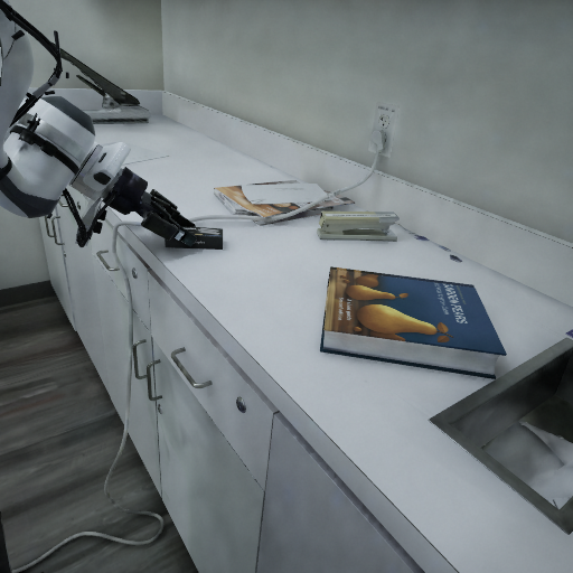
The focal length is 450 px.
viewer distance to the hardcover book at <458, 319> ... 0.647 m
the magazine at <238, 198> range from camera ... 1.081 m
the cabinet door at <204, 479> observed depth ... 0.887 m
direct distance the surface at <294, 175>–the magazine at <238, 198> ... 0.360 m
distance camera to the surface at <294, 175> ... 1.385 m
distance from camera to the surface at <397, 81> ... 1.032 m
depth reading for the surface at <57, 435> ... 1.516 m
